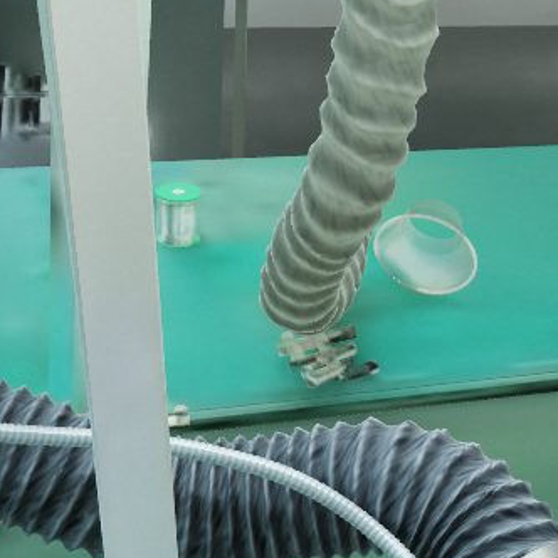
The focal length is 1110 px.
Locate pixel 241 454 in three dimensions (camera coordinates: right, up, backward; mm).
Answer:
(-21, -98, -629)

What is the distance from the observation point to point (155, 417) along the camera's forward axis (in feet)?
1.736

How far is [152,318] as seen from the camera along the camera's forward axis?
513 mm

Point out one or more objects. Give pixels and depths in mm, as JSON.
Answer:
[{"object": "spool", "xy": [173, 234], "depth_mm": 1383}, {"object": "light grey post", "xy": [91, 68], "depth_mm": 464}, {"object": "beige-grey blocky clips", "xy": [294, 348], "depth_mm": 1124}, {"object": "fume extractor hose", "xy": [390, 506], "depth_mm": 634}]

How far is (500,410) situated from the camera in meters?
1.099

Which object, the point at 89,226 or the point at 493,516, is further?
the point at 493,516

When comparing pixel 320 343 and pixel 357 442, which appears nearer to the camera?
pixel 357 442

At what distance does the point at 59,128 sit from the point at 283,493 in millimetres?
280

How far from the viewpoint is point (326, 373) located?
43.36 inches

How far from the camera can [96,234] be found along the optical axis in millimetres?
488

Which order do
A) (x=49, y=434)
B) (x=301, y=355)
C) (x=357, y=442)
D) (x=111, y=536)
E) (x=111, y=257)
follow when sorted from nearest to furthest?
(x=111, y=257)
(x=111, y=536)
(x=49, y=434)
(x=357, y=442)
(x=301, y=355)

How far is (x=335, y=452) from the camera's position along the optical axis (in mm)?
650

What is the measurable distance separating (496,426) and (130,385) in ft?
2.059

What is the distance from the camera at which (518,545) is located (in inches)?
23.87

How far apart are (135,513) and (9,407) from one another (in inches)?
5.43

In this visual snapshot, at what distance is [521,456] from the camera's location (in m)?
1.029

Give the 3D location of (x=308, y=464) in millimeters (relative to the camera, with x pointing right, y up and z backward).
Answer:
(17, -107, -651)

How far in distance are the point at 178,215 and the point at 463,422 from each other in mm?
474
